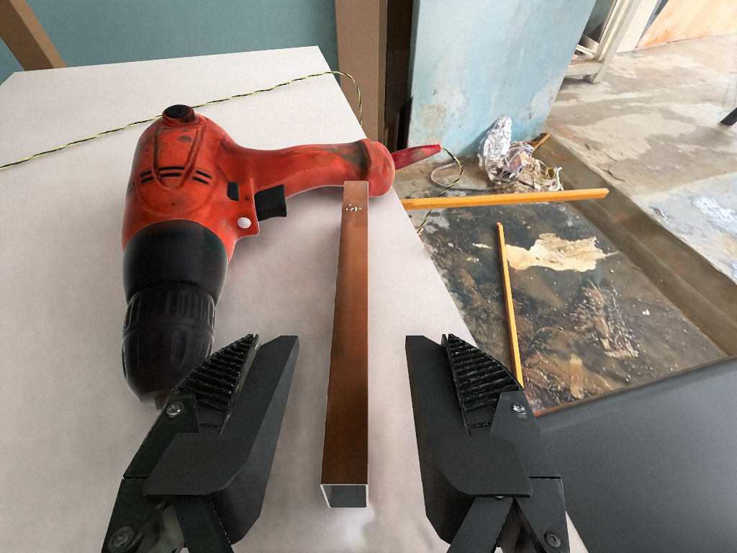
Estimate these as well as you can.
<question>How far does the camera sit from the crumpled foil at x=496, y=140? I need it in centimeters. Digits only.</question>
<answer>119.9</answer>
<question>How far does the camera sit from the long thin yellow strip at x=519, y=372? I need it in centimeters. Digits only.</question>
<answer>74.7</answer>
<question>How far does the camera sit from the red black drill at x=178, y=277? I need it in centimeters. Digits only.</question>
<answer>17.7</answer>
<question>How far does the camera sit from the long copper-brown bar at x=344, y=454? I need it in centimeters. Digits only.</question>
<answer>13.2</answer>
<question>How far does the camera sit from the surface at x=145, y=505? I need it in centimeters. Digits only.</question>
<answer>8.9</answer>
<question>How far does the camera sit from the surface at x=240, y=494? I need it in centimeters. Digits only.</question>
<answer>9.8</answer>
